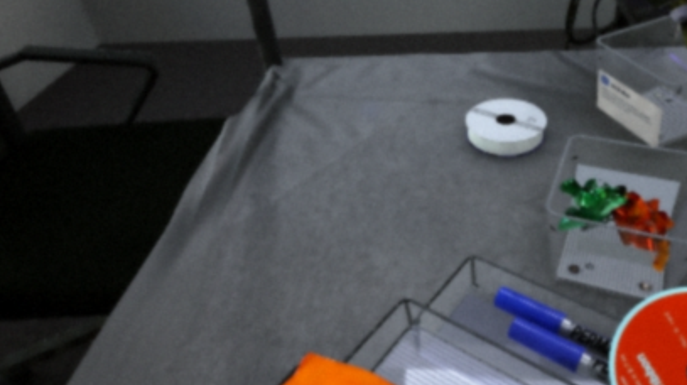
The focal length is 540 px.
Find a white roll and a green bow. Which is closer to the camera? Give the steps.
White roll: pixel (483, 122), depth ~ 55.6 cm
Green bow: pixel (601, 205), depth ~ 39.2 cm
Depths: 39.2 < 55.6
Closer to the camera: green bow
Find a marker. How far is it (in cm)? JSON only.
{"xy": [564, 353], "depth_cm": 33.5}
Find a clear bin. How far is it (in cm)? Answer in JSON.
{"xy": [659, 98], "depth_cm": 45.0}
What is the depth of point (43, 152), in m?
1.096
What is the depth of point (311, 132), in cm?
59.9
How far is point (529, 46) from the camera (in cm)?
237.6
